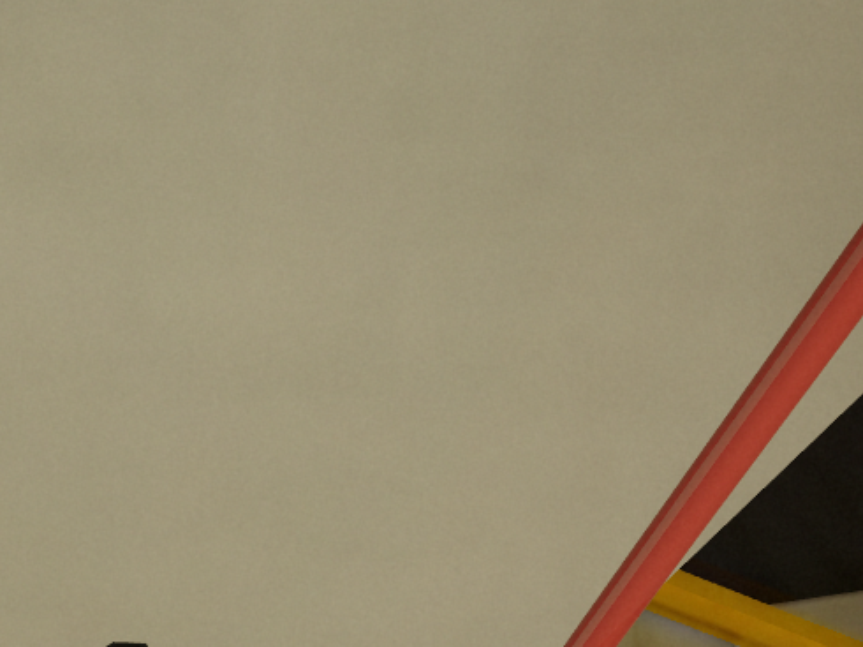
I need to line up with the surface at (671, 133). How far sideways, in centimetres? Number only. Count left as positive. -3.9
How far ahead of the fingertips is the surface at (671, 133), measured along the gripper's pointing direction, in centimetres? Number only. 6.5
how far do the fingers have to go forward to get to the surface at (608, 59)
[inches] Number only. 2.5
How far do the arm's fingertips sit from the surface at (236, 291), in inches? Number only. 3.0
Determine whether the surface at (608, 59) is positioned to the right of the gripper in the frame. Yes
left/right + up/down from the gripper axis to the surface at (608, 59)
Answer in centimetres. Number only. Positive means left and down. -3.1, -2.7
